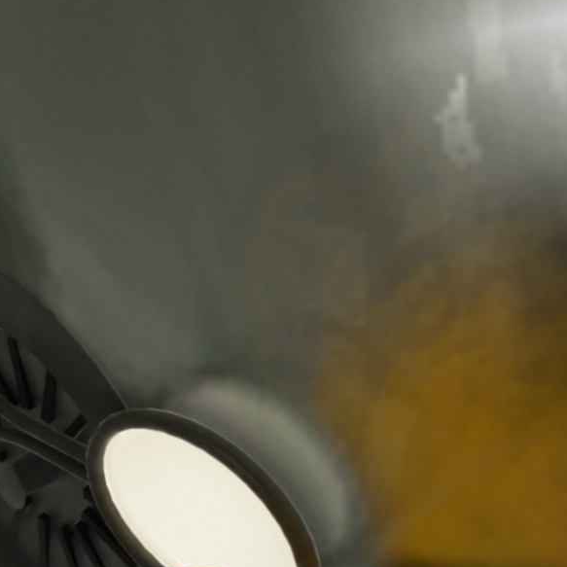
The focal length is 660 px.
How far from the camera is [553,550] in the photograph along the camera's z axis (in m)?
0.075

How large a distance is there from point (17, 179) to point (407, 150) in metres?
0.069

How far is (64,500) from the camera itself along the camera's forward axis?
158 millimetres

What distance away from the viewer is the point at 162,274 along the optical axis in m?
0.098

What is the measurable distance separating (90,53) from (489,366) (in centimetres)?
6.6

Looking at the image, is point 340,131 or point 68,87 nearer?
point 340,131

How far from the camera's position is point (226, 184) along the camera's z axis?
8.5cm

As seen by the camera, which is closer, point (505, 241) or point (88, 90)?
point (505, 241)

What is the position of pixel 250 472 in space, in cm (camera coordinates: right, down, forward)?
(-0.4, 2.5, 8.6)

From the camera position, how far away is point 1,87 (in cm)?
10.2

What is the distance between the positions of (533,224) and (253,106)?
0.035 m

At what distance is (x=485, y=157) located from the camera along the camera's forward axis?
6.6 centimetres

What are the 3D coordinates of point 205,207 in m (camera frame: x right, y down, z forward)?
(-0.011, -0.010, 0.088)

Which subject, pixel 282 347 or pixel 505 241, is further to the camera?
pixel 282 347

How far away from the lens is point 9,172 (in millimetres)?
109

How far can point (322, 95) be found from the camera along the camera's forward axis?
0.241 feet
